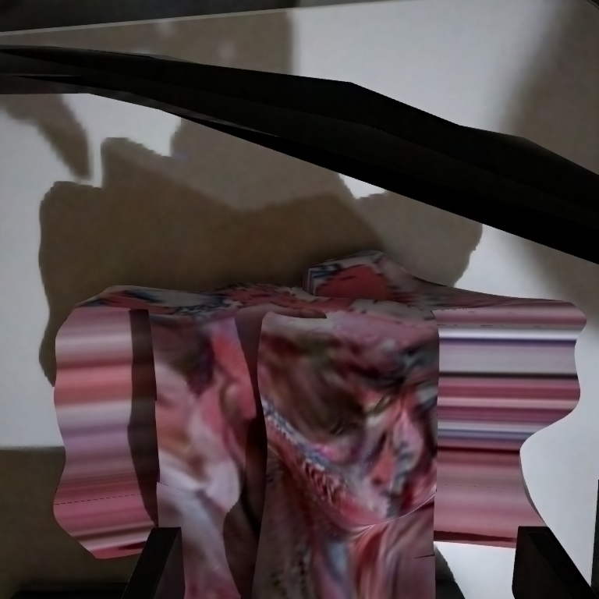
Prompt: Estimate the camera's range to point <544, 130>.
Response: approx. 232 mm

Prompt: Is point <534, 417> inside 50 mm of the manipulator's finger tips?
Response: no

Prompt: How distant is point <427, 382> from the gripper fingertips?
Response: approx. 47 mm

Prompt: How far to the side of the end effector does point <544, 130> lie?
Response: 110 mm to the right

